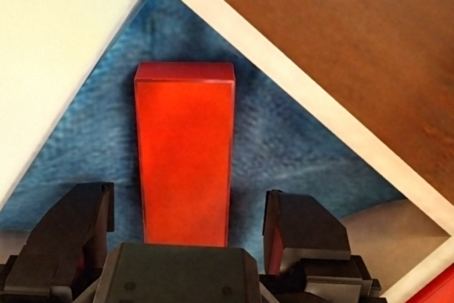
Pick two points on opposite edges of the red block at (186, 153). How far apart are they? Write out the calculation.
Physical span ≈ 2.8 cm
Edge pixels: (139, 152), (231, 155)
Span in pixels = √((231 − 139)² + (155 − 152)²) = 92 px
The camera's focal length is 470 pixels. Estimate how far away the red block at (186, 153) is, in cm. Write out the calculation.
Depth = focal length × physical span / span in pixels = 470 × 2.8 / 92 = 14.3 cm
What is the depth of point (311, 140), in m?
0.148
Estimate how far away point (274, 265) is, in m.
0.123
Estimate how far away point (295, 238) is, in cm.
11.6
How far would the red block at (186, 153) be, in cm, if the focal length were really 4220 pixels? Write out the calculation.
Depth = focal length × physical span / span in pixels = 4220 × 2.8 / 92 = 128.4 cm
